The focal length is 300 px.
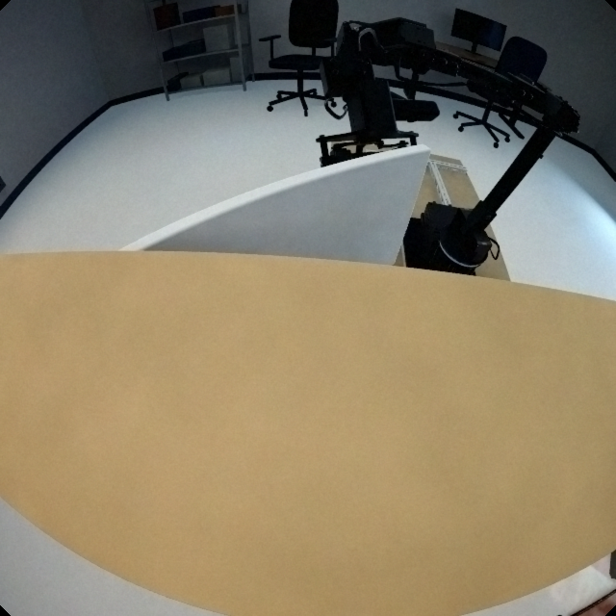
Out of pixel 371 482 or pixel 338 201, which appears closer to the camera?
pixel 371 482

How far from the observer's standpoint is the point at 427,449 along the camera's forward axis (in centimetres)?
6.7

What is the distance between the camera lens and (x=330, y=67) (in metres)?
0.194

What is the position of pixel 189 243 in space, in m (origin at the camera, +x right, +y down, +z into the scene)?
(-0.058, -0.031, 0.133)

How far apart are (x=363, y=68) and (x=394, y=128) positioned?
0.214 feet

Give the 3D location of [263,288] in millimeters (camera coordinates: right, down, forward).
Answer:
(-14, -6, 93)

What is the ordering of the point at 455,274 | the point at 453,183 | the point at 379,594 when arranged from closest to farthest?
the point at 379,594
the point at 455,274
the point at 453,183

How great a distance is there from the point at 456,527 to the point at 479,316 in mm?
66

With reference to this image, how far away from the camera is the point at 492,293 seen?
0.302 ft

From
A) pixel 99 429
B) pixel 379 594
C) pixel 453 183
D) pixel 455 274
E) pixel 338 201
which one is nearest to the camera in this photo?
pixel 379 594

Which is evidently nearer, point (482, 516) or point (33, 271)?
point (482, 516)

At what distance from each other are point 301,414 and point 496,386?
5.9 cm

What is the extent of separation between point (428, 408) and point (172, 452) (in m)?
0.070

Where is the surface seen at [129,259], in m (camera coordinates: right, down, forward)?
(-0.070, -0.019, 0.101)

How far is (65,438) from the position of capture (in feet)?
0.213

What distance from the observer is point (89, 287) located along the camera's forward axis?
9.4cm

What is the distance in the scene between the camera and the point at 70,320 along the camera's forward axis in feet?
0.284

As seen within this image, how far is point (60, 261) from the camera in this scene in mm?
102

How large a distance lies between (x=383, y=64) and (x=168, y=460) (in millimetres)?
347

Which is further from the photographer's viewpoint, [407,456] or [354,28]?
[354,28]

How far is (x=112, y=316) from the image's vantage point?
0.288ft

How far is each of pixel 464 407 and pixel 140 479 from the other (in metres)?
0.093

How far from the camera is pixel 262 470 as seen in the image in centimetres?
6.5
